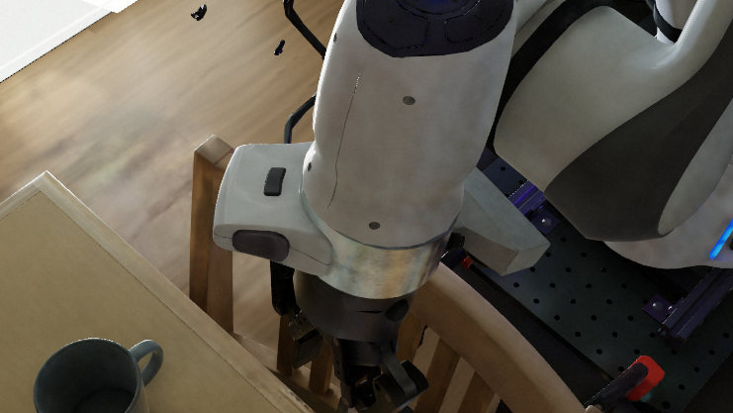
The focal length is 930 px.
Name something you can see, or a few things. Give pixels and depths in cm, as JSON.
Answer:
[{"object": "grey mug", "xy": [101, 412], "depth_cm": 84.6}]

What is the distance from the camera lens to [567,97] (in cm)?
44.9

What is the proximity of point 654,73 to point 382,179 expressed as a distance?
13.5cm

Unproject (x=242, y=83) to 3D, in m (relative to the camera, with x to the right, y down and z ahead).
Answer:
(-0.280, -0.277, 2.116)

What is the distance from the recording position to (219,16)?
2.234m

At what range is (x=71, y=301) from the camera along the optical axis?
0.916m

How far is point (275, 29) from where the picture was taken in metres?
2.216

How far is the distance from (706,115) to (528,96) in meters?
0.083

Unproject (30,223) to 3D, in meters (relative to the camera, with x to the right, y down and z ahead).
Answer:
(-0.349, 0.018, 0.966)

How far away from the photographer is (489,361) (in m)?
0.819

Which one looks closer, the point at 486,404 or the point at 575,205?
the point at 575,205

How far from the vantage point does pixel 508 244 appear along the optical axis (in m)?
0.547

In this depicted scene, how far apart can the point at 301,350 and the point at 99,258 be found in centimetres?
36.8

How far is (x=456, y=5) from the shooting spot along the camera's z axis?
401mm

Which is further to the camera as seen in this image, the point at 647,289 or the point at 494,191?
the point at 647,289

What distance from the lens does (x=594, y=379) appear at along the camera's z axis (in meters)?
0.882

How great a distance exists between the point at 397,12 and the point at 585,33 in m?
0.110
